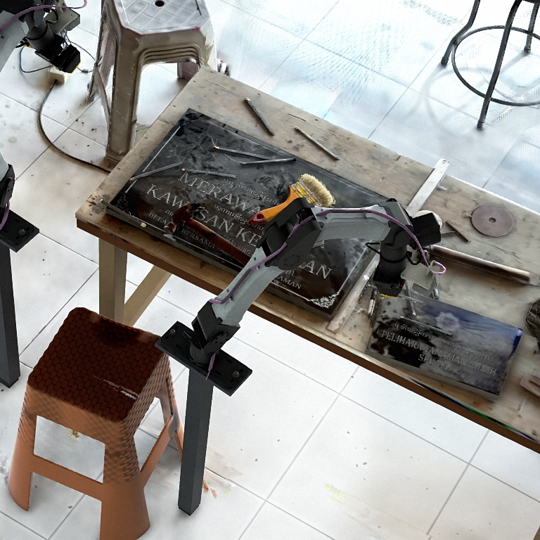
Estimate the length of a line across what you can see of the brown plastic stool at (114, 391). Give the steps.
Real size ≈ 43.2 cm
Edges: (77, 490), (139, 328)
Apparent size = √((139 − 77)² + (490 − 328)²) = 173 px
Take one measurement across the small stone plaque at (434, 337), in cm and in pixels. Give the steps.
Real size ≈ 31.7 cm
Edges: (377, 318), (510, 364)
Apparent size = √((510 − 377)² + (364 − 318)²) = 141 px
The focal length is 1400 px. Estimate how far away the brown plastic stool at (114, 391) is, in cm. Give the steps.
Distance from the camera = focal length × real size ÷ apparent size = 1400 × 43.2 ÷ 173 = 349.6 cm
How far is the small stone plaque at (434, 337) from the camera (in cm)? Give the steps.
Distance from the camera = focal length × real size ÷ apparent size = 1400 × 31.7 ÷ 141 = 314.8 cm
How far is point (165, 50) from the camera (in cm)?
404.2
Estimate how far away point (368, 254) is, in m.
3.316
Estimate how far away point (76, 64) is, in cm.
316.9
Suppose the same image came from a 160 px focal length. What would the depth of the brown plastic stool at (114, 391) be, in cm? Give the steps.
Distance from the camera = focal length × real size ÷ apparent size = 160 × 43.2 ÷ 173 = 40.0 cm
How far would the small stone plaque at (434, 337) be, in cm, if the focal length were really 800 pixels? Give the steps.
Distance from the camera = focal length × real size ÷ apparent size = 800 × 31.7 ÷ 141 = 179.9 cm
